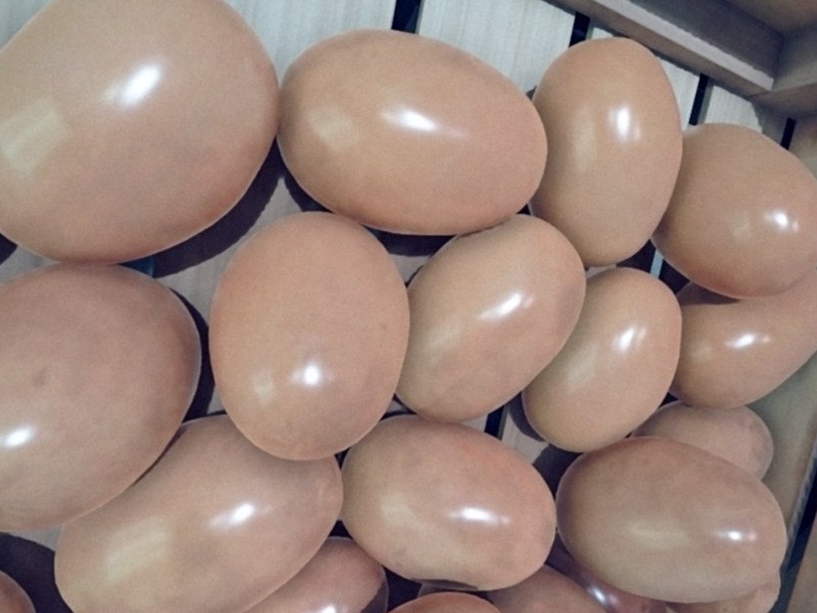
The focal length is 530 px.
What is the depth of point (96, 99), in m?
0.113
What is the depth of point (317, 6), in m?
0.180
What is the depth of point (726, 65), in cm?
24.1
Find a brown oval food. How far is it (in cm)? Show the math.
Position in the image: (167, 92)
Endpoints: (6, 237), (234, 9)
Span in the image = sqrt((234 - 6)**2 + (237 - 9)**2) = 322 px
Real span ~ 7.7 cm
Distance = focal length * real span / span in the image = 530 * 7.7 / 322 = 12.7 cm
